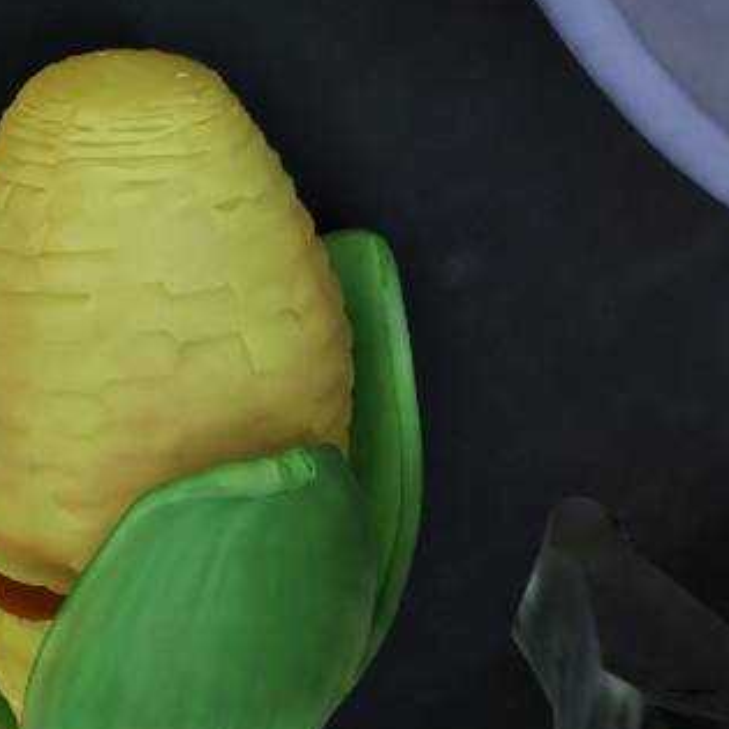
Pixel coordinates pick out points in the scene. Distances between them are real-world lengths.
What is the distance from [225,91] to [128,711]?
0.052 m

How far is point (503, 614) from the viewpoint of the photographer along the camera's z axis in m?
0.187

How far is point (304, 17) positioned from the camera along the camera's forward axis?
13.5 cm

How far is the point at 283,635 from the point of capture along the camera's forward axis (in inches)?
4.67

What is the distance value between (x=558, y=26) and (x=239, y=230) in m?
0.038

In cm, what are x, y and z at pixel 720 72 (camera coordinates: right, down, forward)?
(2.5, -2.1, 10.5)

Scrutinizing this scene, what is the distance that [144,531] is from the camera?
0.365 feet

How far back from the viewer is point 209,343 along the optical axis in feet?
0.365

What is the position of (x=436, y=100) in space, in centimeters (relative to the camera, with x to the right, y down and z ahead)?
(0.7, -2.6, 14.4)

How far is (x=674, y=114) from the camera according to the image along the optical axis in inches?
3.35

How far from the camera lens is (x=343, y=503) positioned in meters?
0.118

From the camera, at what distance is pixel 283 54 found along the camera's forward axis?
5.39 inches

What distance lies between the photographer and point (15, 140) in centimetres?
11.2

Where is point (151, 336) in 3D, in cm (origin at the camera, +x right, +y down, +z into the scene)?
(-1.6, -0.2, 10.9)
